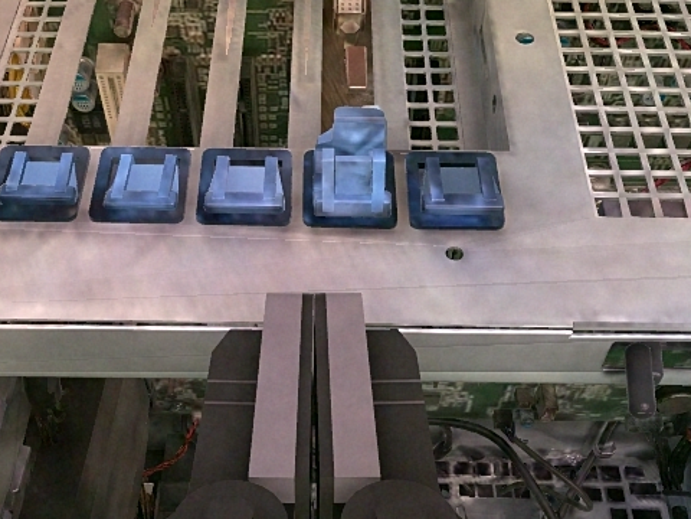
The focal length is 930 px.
[request] how far till the fingertips are even with the point at (331,55)
Answer in a sentence.
[reply] It's 128 millimeters.
[request] How much left-right adjustment before the fingers are lined up with the point at (331,55)? Answer in a sentence.
[reply] It comes to 5 millimeters to the right.
[request] What's the sideways correction so the jaws line up with the point at (10,447)? Tell me briefly.
[reply] 108 millimeters to the left, roughly.
